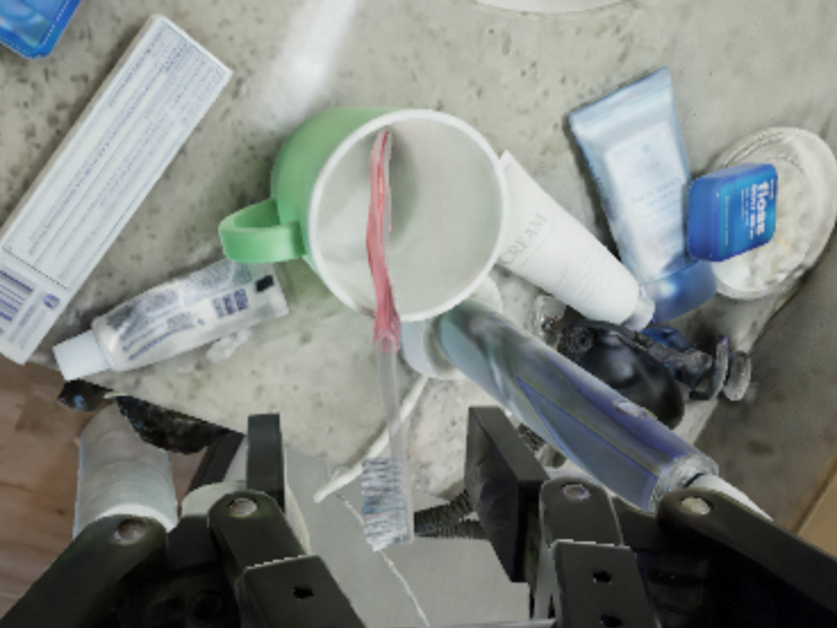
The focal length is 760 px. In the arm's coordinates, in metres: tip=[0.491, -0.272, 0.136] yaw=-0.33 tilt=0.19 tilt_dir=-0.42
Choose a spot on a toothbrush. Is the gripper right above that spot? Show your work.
Toothbrush: at (383, 490)
Where the gripper would land: (242, 263)
Error right in the picture ~ 0.014 m
Error up in the picture ~ -0.031 m
Picture right, in the arm's axes = (cos(yaw), sin(yaw)) = (cos(-0.33), sin(-0.33)) = (0.946, -0.324)
Picture up, in the arm's axes = (-sin(yaw), cos(yaw)) = (0.324, 0.946)
Move = error right * picture right + error up * picture up = 0.014 * (0.946, -0.324) + (-0.031) * (0.324, 0.946) = (0.003, -0.034) m
Target = tip + move = (0.491, -0.272) + (0.003, -0.034) = (0.494, -0.306) m
Distance to move = sqrt(0.003**2 + (-0.034)**2) = 0.034 m
Lined up (within 0.02 m)? 0.034 >= 0.02, so no
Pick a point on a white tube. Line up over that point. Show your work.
White tube: at (531, 249)
Where the gripper would land: (242, 263)
Error right in the picture ~ 0.136 m
Error up in the picture ~ 0.000 m
Picture right, in the arm's axes = (cos(yaw), sin(yaw)) = (cos(-0.33), sin(-0.33)) = (0.946, -0.324)
Picture up, in the arm's axes = (-sin(yaw), cos(yaw)) = (0.324, 0.946)
Move = error right * picture right + error up * picture up = 0.136 * (0.946, -0.324) + 0.000 * (0.324, 0.946) = (0.129, -0.044) m
Target = tip + move = (0.491, -0.272) + (0.129, -0.044) = (0.620, -0.316) m
Distance to move = sqrt(0.129**2 + (-0.044)**2) = 0.136 m
Already lined up (within 0.02 m)? 0.136 >= 0.02, so no
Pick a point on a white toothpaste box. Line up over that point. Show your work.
White toothpaste box: at (39, 287)
Where the gripper would land: (242, 263)
Error right in the picture ~ -0.084 m
Error up in the picture ~ 0.003 m
Picture right, in the arm's axes = (cos(yaw), sin(yaw)) = (cos(-0.33), sin(-0.33)) = (0.946, -0.324)
Picture up, in the arm's axes = (-sin(yaw), cos(yaw)) = (0.324, 0.946)
Move = error right * picture right + error up * picture up = -0.084 * (0.946, -0.324) + 0.003 * (0.324, 0.946) = (-0.078, 0.030) m
Target = tip + move = (0.491, -0.272) + (-0.078, 0.030) = (0.413, -0.242) m
Distance to move = sqrt((-0.078)**2 + 0.030**2) = 0.084 m
Already lined up (within 0.02 m)? 0.084 >= 0.02, so no
